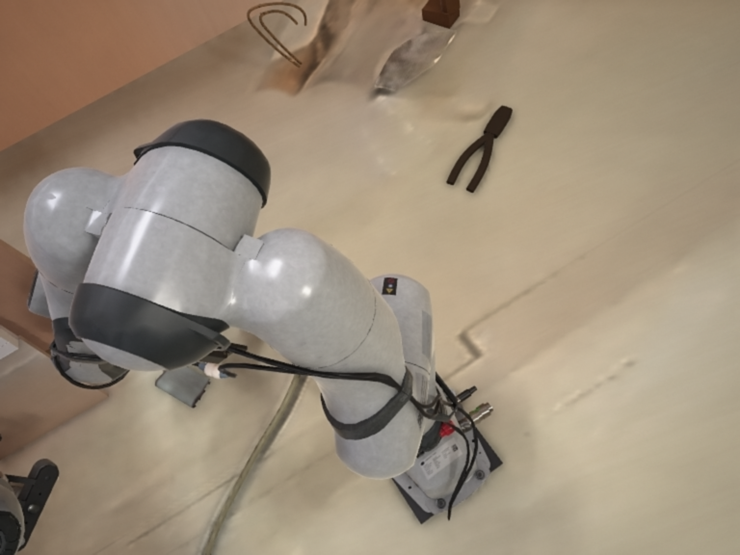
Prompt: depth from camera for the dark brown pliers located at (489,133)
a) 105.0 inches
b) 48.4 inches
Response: b) 48.4 inches

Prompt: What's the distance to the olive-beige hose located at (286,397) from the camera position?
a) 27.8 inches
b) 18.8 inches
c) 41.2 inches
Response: c) 41.2 inches

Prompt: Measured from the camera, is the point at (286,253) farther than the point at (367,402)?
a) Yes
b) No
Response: b) No

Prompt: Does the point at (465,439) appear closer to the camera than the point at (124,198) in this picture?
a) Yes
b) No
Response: b) No

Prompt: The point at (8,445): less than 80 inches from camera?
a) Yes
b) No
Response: a) Yes

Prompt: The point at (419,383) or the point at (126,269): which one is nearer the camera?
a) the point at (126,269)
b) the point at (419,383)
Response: a) the point at (126,269)

